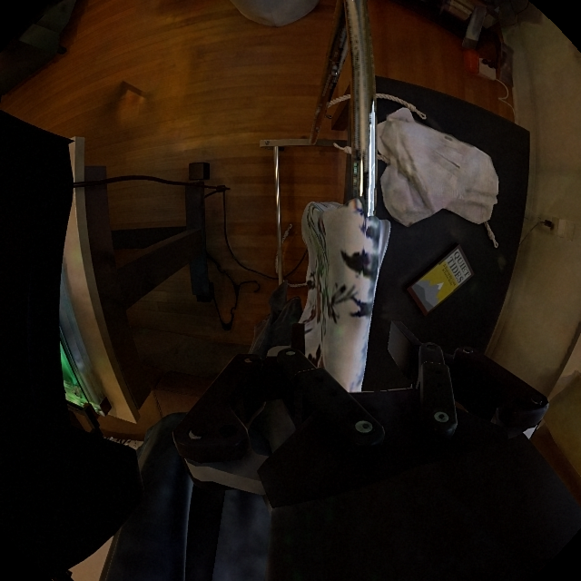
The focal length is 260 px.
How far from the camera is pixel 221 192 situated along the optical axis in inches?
38.49

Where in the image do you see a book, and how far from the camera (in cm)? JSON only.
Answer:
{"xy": [426, 295], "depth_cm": 60.2}

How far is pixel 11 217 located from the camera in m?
0.011

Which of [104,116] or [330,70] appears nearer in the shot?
[330,70]

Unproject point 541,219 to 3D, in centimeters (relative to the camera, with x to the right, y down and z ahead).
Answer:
(108.8, -30.9, 71.2)

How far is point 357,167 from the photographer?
150 mm

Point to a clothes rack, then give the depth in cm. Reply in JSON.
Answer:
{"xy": [356, 21], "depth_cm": 10.5}

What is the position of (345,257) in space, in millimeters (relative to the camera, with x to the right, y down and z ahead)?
(37, -22, 170)

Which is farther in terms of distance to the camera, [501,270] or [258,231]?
[258,231]

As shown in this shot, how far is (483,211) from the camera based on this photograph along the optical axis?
50.2 centimetres

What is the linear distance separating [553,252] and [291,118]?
1.204 m

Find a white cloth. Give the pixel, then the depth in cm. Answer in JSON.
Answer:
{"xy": [467, 188], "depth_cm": 47.6}

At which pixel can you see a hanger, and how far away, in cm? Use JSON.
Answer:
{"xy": [228, 326], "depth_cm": 120.6}

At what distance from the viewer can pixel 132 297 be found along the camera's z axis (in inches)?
21.11

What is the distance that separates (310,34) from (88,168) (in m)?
1.021

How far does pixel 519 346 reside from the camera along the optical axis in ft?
2.781

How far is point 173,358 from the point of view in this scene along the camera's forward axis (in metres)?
1.068

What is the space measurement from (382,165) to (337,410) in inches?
22.71

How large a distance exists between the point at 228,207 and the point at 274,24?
0.852 metres

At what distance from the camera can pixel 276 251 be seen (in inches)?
41.84

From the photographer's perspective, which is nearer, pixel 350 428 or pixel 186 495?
pixel 350 428
